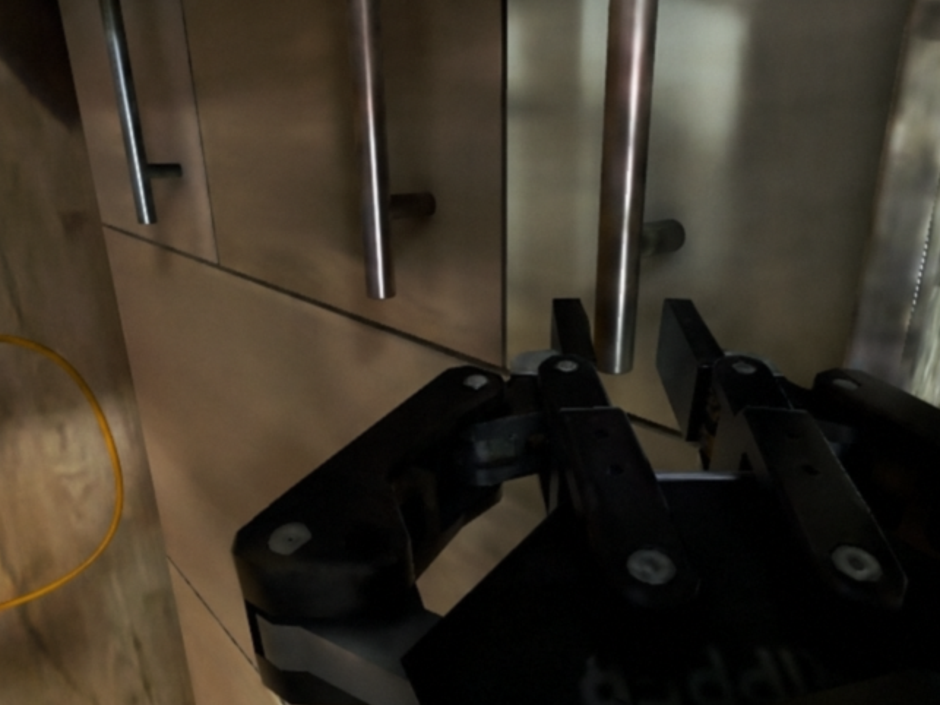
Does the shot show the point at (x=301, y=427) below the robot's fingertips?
yes
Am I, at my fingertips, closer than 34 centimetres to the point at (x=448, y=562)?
yes
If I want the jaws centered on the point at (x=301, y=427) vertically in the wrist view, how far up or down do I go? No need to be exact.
down by 16 centimetres
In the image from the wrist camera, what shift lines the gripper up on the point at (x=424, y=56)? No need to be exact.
left by 6 centimetres / up by 7 centimetres
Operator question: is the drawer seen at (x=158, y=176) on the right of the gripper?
no
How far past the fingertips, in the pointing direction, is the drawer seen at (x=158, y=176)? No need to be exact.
31 centimetres
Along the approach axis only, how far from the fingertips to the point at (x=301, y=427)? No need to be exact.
19 centimetres
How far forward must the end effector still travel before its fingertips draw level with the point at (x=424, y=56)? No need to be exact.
12 centimetres
